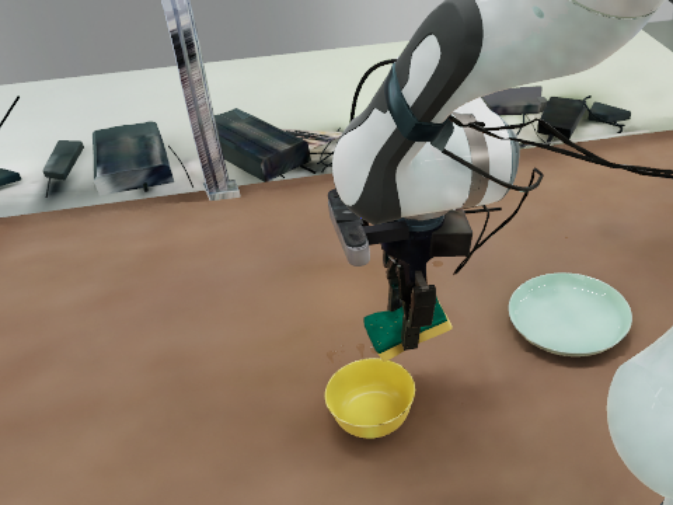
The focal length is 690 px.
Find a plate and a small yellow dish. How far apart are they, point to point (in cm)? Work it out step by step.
Plate: at (606, 320), depth ~ 106.5 cm
Small yellow dish: at (375, 390), depth ~ 97.0 cm
Gap in the image plane ~ 36.2 cm
Depth gap = 106.5 - 97.0 = 9.5 cm
Distance = sqrt(gap in the image plane**2 + depth gap**2) = sqrt(36.2**2 + 9.5**2) = 37.4 cm
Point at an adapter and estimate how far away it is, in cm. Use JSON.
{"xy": [69, 153], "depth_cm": 156.0}
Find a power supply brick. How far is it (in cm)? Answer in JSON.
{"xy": [286, 149], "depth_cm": 145.5}
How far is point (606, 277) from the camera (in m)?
1.16
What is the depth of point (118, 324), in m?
1.11
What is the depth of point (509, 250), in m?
1.23
